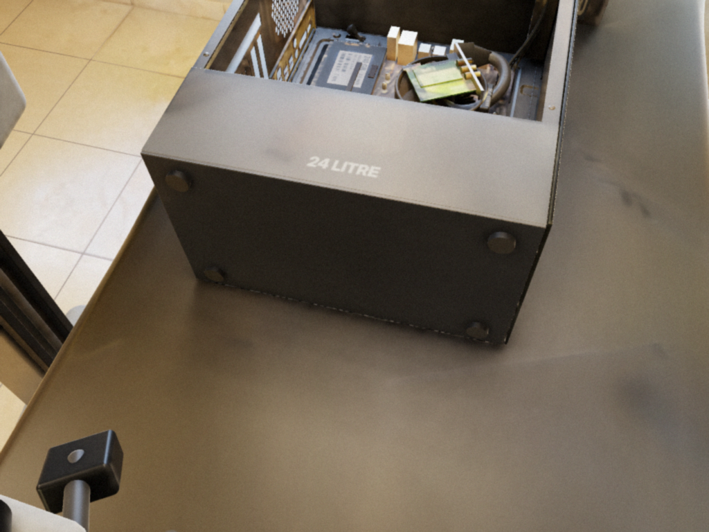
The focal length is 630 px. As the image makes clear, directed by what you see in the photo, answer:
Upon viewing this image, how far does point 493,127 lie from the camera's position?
50.0 centimetres

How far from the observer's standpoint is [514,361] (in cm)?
60.1

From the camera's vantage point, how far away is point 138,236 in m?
0.680

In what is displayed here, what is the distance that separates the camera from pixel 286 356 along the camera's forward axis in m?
0.602

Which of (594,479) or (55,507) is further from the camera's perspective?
(594,479)

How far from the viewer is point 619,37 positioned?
0.877m

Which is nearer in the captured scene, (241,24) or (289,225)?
(289,225)

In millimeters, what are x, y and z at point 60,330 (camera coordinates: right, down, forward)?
(-479, 104, 1031)

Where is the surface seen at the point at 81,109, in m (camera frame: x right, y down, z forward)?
(-0.877, -0.504, 2.031)

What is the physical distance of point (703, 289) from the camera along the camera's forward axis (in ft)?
2.123

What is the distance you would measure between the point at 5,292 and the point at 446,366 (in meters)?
0.641

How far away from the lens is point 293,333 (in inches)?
24.26

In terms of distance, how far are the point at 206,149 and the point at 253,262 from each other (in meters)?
0.132

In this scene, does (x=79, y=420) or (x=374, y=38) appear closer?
(x=79, y=420)

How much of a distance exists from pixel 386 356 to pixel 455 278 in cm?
12.0

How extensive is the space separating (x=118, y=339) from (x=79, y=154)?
149.7 centimetres

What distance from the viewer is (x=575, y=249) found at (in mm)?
674
